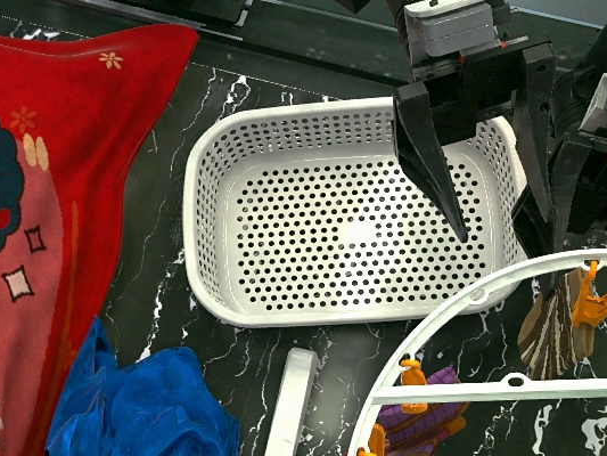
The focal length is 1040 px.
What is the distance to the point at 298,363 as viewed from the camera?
1101 millimetres

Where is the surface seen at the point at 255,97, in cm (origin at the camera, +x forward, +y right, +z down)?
(124.2, -5.7, -15.6)

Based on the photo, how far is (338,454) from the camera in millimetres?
1092

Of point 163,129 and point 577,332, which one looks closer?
point 577,332

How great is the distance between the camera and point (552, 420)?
1.082 meters

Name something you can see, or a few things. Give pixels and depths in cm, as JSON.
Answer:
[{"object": "white perforated basket", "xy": [251, 167], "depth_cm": 120.7}, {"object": "white oval hanger", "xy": [419, 396], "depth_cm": 65.6}]

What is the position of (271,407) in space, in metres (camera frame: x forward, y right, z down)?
(1.116, -0.034, 0.192)

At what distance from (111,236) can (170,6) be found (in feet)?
1.010

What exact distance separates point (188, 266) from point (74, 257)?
0.445ft

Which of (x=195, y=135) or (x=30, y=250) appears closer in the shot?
(x=30, y=250)

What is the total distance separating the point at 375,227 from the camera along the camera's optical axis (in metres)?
1.166

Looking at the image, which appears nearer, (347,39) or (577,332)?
(577,332)

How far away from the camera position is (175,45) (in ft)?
4.033

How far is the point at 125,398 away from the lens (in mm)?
1101

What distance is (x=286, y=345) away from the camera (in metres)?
1.137

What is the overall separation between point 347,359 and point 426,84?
46.2 cm

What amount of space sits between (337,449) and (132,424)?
21.6 cm

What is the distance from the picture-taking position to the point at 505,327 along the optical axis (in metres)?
1.119
